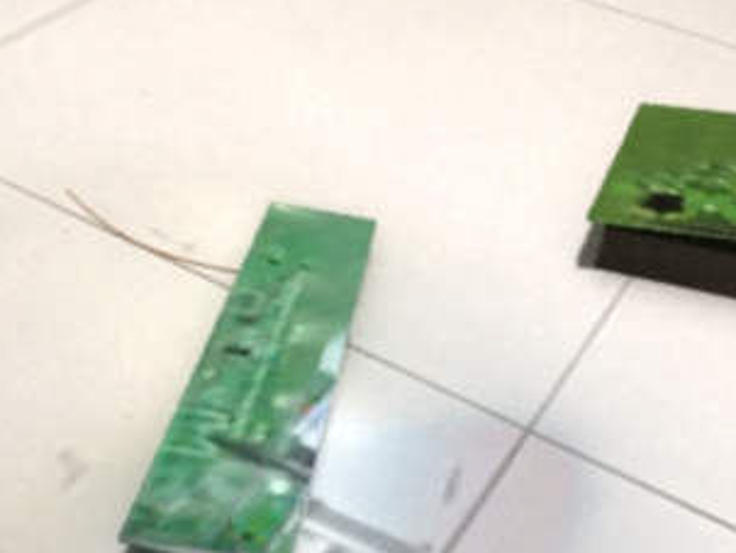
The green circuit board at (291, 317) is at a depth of 50.0 centimetres.
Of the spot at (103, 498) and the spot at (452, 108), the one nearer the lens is the spot at (103, 498).
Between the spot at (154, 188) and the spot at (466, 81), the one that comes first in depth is the spot at (154, 188).
